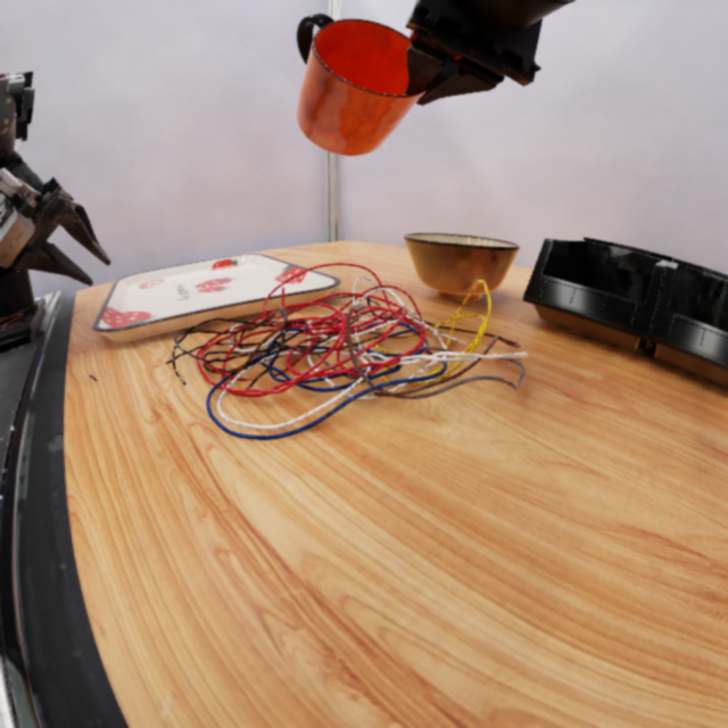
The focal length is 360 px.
How far is the black compartment organizer box at (x=612, y=287) from where the picture was taken in millimetres? Reply in plain English. Answer: The camera is separated from the black compartment organizer box at (x=612, y=287) by 365 millimeters.
Estimate the distance from the camera to the white tray at (x=125, y=313). Answer in millimetres. Reply in plain English. Answer: The camera depth at the white tray at (x=125, y=313) is 349 millimeters.
distance from the red cable at (x=278, y=389) to the white tray at (x=125, y=313) in millimetres? Reply in plain English. Answer: The red cable at (x=278, y=389) and the white tray at (x=125, y=313) sit about 291 millimeters from each other.
What is the Euclidean distance between the long white cable at (x=451, y=360) and the black compartment organizer box at (x=612, y=287) in millimetres? Reply in plain English. Answer: A straight line from the long white cable at (x=451, y=360) to the black compartment organizer box at (x=612, y=287) would be 335 millimeters long.
